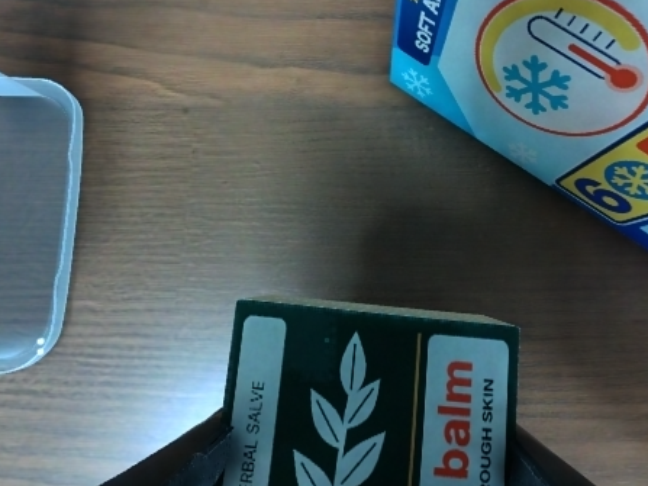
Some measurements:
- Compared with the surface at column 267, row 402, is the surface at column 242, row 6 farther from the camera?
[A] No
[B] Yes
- B
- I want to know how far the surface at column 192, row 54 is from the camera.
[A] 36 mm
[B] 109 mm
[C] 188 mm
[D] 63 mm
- C
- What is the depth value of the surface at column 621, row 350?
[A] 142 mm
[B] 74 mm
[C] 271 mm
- A
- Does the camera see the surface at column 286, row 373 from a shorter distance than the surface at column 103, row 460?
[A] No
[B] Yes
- B
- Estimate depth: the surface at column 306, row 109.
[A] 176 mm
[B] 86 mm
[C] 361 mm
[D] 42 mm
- A
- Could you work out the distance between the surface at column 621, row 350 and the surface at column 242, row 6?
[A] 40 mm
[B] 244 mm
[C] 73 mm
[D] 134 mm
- B
